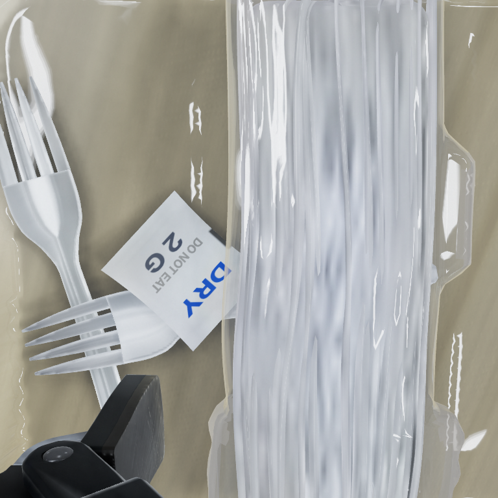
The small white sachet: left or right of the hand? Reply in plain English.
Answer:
Left for the small white sachet.
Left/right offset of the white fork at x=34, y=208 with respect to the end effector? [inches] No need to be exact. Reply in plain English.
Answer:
Should be 4in left.
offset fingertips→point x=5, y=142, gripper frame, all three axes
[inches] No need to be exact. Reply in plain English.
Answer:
To get to point x=5, y=142: 5in left, 2in up and 3in forward.
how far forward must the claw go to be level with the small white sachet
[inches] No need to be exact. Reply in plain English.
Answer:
Around 3in to go.
